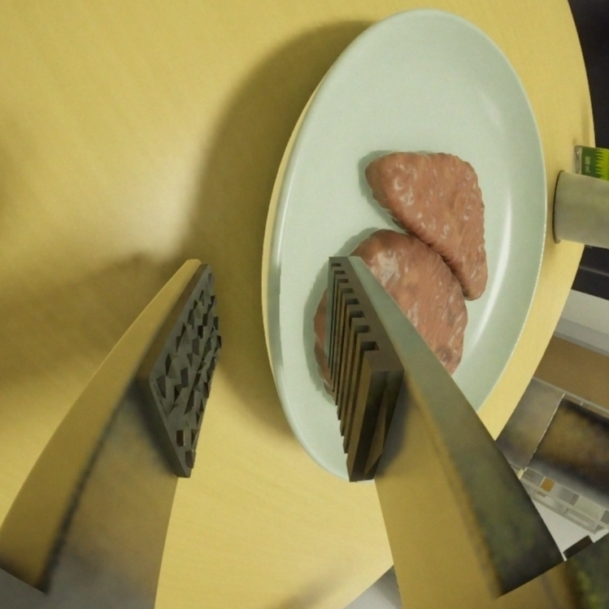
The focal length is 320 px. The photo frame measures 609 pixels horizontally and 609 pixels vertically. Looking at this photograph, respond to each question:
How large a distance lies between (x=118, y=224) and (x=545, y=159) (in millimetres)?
375

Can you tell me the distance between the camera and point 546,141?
0.806 ft

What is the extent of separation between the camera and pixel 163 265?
85 mm

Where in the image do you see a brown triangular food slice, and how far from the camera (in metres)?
(445, 198), 0.123 metres

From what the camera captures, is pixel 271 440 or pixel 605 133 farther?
pixel 605 133

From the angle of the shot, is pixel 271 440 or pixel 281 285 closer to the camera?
pixel 281 285

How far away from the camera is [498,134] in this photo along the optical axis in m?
0.150

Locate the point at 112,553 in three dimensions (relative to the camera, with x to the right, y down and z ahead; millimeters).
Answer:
(-19, 25, 21)

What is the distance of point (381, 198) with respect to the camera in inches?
4.29

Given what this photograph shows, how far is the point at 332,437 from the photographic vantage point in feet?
0.398

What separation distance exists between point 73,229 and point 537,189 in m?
0.245

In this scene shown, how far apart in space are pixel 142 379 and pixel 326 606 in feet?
1.470

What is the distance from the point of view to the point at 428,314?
0.450ft

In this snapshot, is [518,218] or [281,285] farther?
[518,218]

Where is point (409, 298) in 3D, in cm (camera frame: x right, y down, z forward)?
(4.2, -0.2, 12.4)

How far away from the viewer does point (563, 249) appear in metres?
0.384

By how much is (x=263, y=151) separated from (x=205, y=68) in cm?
3.3

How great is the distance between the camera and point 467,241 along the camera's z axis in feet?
0.474
